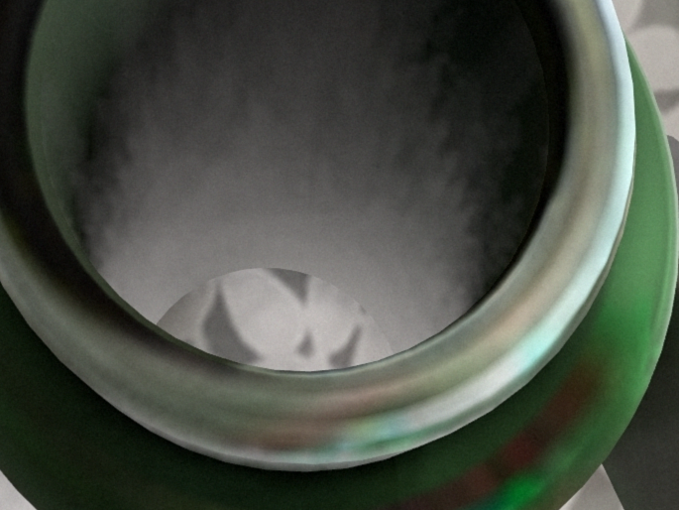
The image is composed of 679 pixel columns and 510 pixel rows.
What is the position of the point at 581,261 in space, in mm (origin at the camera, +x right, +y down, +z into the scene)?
(8, 0, 41)

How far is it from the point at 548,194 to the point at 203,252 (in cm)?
9.1

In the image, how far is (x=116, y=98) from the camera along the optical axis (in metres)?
0.06

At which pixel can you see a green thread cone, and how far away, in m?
(438, 95), 0.062 m

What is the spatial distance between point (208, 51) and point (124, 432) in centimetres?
2.5

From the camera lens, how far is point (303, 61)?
6.9 cm

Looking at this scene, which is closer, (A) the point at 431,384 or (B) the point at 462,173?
(A) the point at 431,384

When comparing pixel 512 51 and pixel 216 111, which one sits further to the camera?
pixel 216 111

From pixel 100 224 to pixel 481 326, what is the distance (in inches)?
1.47

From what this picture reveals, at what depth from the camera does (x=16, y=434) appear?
50mm

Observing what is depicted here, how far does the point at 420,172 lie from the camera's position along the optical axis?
0.08 metres

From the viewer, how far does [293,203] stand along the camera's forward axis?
11.3 cm

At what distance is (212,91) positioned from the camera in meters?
0.07

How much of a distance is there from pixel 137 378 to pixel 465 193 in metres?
0.03

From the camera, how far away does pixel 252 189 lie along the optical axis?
4.19 inches

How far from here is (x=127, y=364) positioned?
1.57 inches

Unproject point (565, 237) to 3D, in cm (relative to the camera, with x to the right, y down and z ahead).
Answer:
(0.8, -0.1, 4.1)
